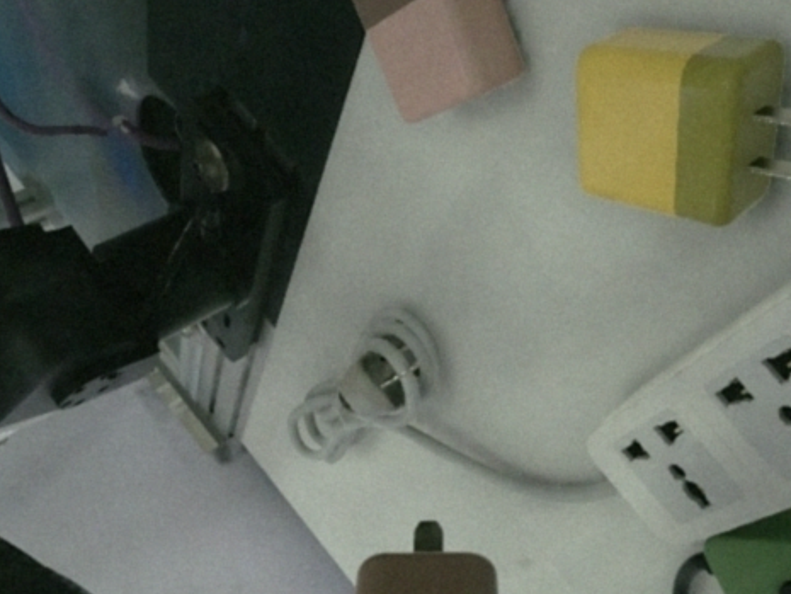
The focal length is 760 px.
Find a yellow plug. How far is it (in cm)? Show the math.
Location: (693, 119)
Edges: (692, 220), (707, 32)
Apparent span = sqrt((707 - 692)**2 + (220 - 32)**2) = 189 px
Real span ~ 4.5 cm
Depth = focal length * real span / apparent span = 760 * 4.5 / 189 = 18.1 cm
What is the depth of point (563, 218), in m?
0.264
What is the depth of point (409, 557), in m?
0.142
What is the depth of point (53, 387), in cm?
36.7
